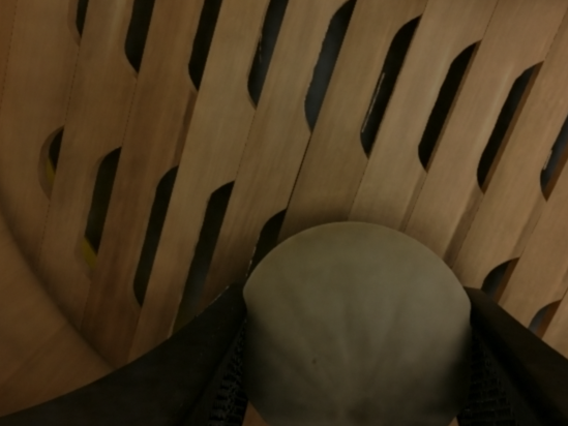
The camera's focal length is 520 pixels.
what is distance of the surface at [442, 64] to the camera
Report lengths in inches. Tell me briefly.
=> The estimated depth of the surface at [442, 64] from the camera is 4.3 inches.
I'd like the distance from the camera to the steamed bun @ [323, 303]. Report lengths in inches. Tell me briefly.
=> From the lens, the steamed bun @ [323, 303] is about 3.7 inches away.
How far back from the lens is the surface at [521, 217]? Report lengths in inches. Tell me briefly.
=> From where the picture was taken, the surface at [521, 217] is about 4.6 inches away.
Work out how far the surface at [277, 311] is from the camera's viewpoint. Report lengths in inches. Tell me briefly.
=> From where the picture was taken, the surface at [277, 311] is about 3.8 inches away.
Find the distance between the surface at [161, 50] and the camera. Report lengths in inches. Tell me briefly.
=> The range from the camera to the surface at [161, 50] is 4.5 inches.
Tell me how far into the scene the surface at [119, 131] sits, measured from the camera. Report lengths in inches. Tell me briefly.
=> The depth of the surface at [119, 131] is 4.8 inches.
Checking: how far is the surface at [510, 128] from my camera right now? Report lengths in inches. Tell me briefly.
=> Measured from the camera, the surface at [510, 128] is 4.5 inches away.
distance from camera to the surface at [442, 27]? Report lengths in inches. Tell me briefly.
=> The z-distance from the camera to the surface at [442, 27] is 4.2 inches.
